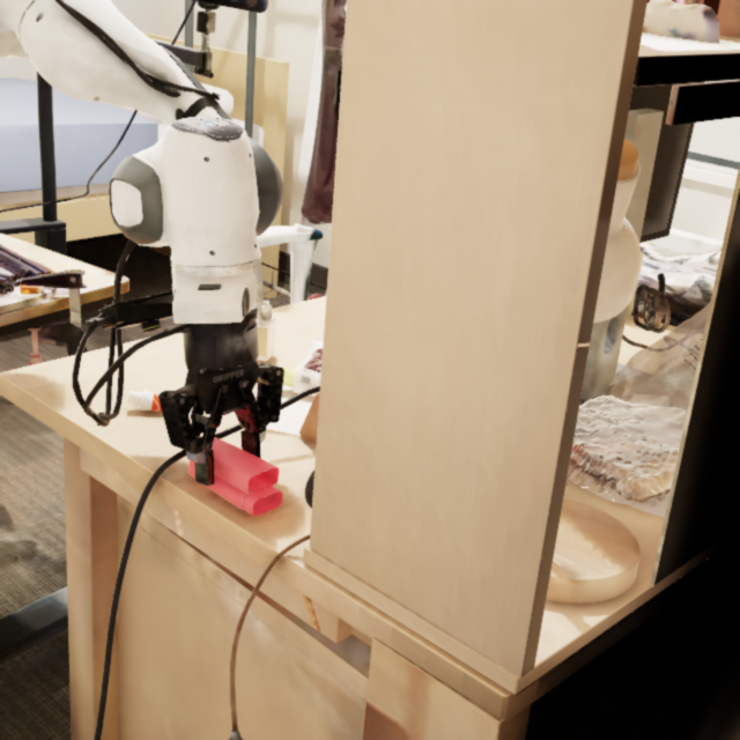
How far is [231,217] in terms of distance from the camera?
1002mm

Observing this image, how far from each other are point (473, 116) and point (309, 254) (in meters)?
1.757

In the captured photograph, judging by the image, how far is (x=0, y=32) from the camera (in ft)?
4.087

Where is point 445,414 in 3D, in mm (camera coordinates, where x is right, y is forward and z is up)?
(59, 843, -35)

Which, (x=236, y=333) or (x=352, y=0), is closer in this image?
(x=352, y=0)

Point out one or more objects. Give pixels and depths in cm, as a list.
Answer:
- red case (236,495): 108.0 cm
- brown cord (235,732): 102.6 cm

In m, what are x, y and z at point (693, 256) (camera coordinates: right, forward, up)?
(0.566, 1.893, 0.199)

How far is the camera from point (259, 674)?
3.818ft

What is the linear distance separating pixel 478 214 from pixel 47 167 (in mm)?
1530

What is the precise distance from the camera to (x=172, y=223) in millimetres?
1016

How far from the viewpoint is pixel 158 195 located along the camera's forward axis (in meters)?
1.025

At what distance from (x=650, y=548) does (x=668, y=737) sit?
30.5 cm

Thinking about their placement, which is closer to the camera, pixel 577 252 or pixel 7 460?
pixel 577 252

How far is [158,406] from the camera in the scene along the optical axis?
4.174 ft

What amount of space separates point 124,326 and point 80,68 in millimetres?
294

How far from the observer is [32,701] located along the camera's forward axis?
1924 mm

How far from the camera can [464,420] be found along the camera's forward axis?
2.726ft

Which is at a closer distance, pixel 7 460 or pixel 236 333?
pixel 236 333
